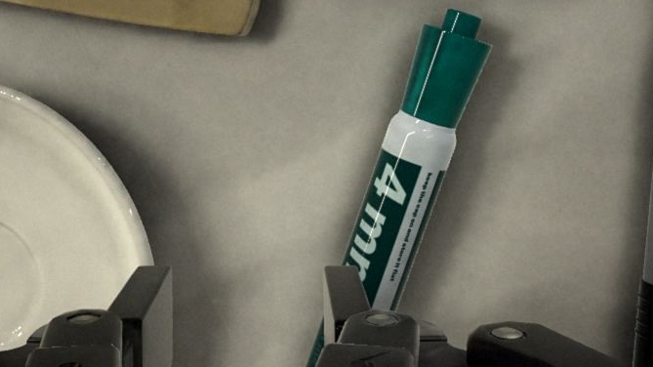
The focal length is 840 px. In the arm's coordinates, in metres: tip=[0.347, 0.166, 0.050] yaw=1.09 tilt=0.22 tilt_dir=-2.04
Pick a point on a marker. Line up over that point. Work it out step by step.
Marker: at (393, 174)
Going straight down, the gripper lands at: (302, 247)
Gap right in the picture ≈ 0.027 m
Gap up in the picture ≈ 0.024 m
Picture right, in the arm's axes = (cos(yaw), sin(yaw)) = (cos(1.09), sin(1.09)) = (0.462, 0.887)
Picture up, in the arm's axes = (-sin(yaw), cos(yaw)) = (-0.887, 0.462)
Move = gap right × picture right + gap up × picture up = 0.027 × (0.462, 0.887) + 0.024 × (-0.887, 0.462) = (-0.009, 0.035) m
New position = tip + move = (0.347, 0.166) + (-0.009, 0.035) = (0.338, 0.201) m
Length of the move = √((-0.009)² + 0.035²) = 0.036 m
Lined up before the move (within 0.02 m)? 0.036 ≥ 0.02, so no
